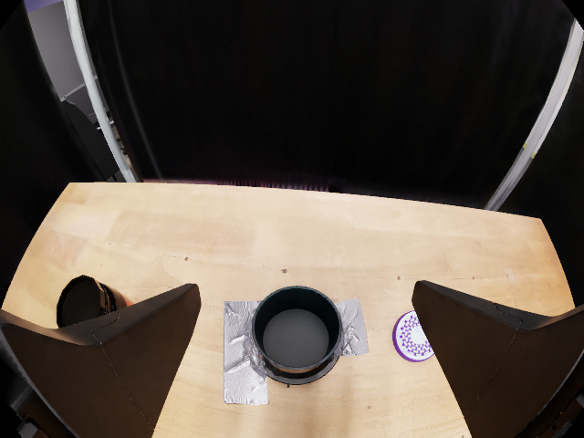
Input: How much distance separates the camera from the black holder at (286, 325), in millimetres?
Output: 253 mm
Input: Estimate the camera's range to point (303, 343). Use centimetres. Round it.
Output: 24 cm
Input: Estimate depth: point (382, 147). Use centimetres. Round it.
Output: 61 cm
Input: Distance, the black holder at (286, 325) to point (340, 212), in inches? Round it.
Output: 7 in
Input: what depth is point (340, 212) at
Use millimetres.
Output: 364 mm
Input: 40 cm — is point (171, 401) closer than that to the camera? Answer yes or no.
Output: yes
